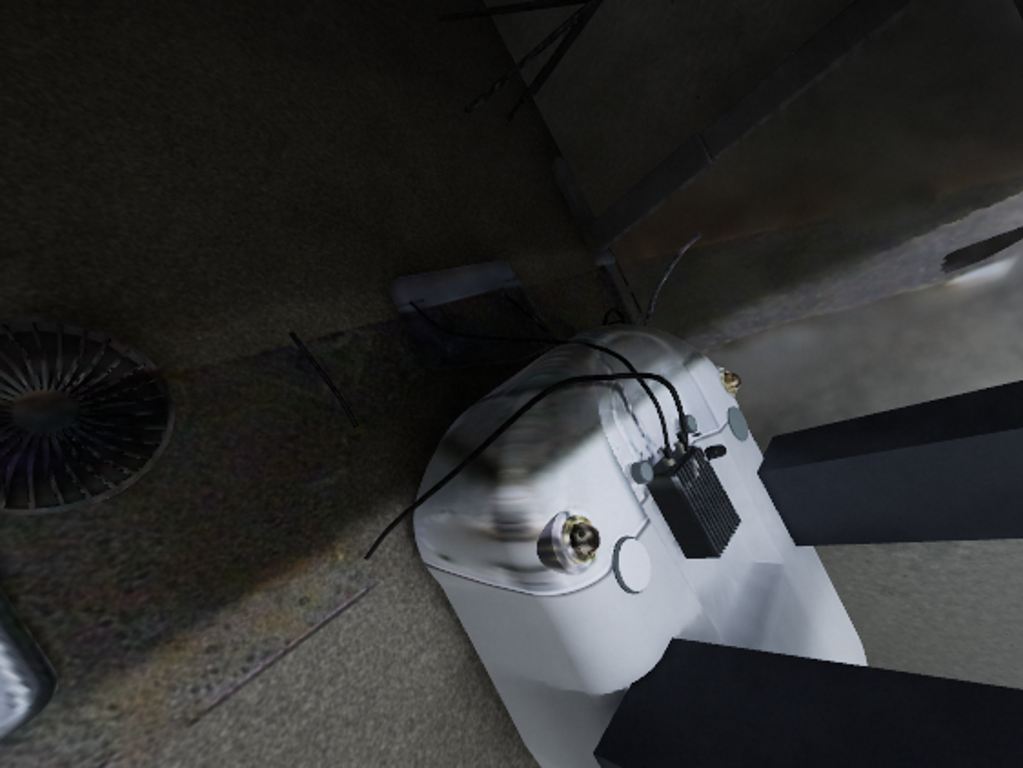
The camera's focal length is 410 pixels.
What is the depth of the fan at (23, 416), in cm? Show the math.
Physical span ≈ 20.4 cm
Endpoints: (23, 316), (23, 515)
Span in pixels = 515 - 316 = 199 px
Distance from the camera = focal length * physical span / span in pixels = 410 * 20.4 / 199 = 42.0 cm
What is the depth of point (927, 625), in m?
1.09
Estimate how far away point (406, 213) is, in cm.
85.9
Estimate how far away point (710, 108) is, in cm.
100.4
